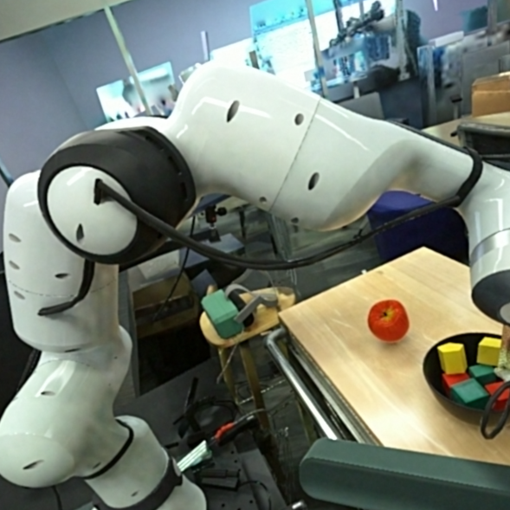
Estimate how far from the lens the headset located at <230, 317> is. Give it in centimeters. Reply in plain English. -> The distance from the camera to the headset located at <230, 317> is 105.7 centimetres.
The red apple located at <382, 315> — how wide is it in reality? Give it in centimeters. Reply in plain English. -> The breadth of the red apple located at <382, 315> is about 7.9 centimetres.
